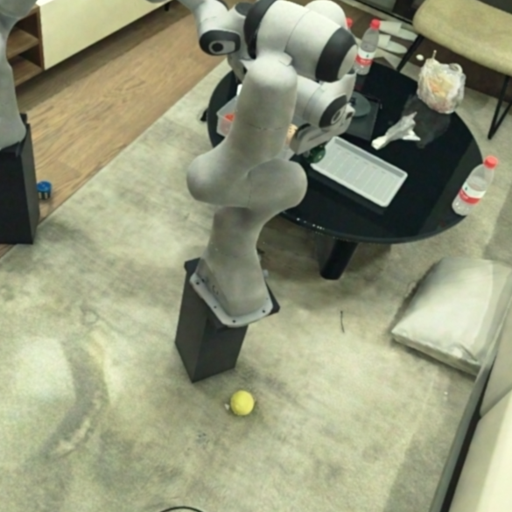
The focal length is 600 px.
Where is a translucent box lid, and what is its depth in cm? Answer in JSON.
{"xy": [372, 185], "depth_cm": 184.5}
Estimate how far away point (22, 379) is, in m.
1.67
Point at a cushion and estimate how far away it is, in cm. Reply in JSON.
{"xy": [458, 321], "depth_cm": 187.2}
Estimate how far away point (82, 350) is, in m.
1.76
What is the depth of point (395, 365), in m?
1.89
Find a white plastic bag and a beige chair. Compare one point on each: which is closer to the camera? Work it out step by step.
White plastic bag: pixel (444, 98), depth ≈ 212.5 cm
Beige chair: pixel (479, 31), depth ≈ 275.3 cm
Comparison: 212.5 < 275.3
Closer: white plastic bag
